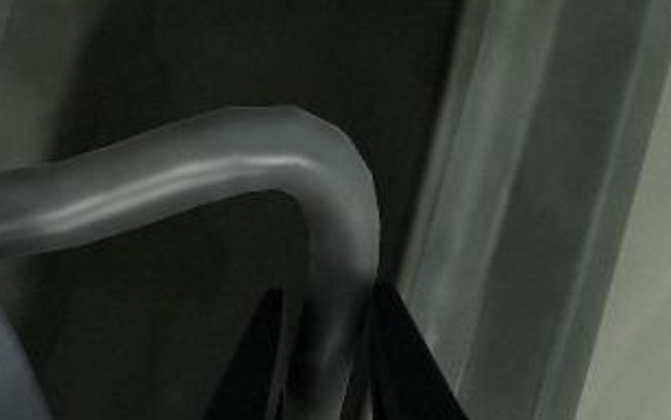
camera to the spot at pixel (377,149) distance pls 6.3 in.
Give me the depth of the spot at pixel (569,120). 6.5 in.
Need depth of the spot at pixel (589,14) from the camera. 6.4 in.
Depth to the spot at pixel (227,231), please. 7.6 in.
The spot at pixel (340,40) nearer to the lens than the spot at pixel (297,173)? No.
